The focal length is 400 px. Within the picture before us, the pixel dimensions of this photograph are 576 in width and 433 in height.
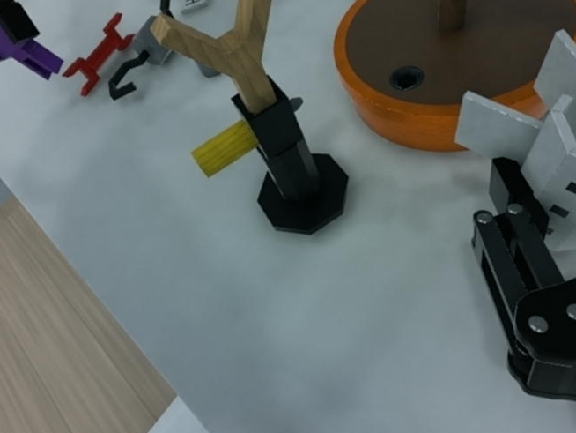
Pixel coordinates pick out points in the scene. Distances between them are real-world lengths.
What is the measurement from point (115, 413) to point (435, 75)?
1.082 metres

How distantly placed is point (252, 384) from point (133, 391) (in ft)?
3.139

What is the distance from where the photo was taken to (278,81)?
0.295 meters

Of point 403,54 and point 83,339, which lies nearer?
point 403,54

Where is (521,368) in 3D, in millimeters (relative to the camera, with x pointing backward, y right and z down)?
(-112, 64, 42)

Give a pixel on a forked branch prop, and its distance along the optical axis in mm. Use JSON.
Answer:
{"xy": [252, 82], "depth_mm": 159}

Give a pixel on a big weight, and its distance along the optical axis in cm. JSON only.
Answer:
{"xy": [141, 41], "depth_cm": 32.6}

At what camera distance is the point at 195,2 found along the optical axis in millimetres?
371

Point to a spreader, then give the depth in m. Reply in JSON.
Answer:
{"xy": [83, 64], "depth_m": 0.346}

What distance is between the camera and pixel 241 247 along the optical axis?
23.5 cm

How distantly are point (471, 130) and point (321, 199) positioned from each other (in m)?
0.095

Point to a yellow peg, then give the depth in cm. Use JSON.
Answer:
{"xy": [210, 160], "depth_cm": 17.8}

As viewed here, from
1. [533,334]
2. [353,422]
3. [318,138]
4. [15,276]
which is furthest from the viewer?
[15,276]

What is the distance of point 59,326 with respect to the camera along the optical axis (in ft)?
3.820

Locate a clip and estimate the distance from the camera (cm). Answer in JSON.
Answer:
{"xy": [37, 62], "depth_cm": 28.3}

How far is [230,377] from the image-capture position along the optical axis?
0.200 m

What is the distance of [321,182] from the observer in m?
0.230

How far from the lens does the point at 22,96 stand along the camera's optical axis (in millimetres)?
389

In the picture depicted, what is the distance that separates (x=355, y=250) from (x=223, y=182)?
101 millimetres

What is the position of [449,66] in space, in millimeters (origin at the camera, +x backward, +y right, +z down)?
(-208, 84, -78)

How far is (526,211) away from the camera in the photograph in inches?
5.13
